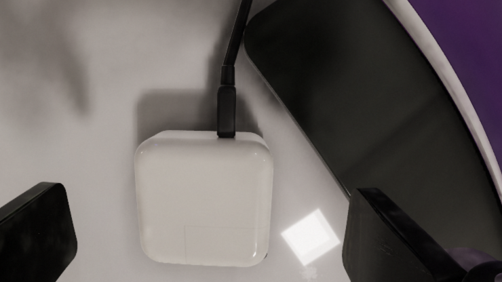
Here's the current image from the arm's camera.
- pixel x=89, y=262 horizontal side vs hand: left
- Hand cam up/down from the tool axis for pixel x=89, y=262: down
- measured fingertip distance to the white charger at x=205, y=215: 15mm
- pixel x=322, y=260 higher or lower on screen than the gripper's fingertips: lower
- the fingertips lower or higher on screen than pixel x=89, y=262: higher
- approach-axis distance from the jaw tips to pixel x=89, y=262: 39mm
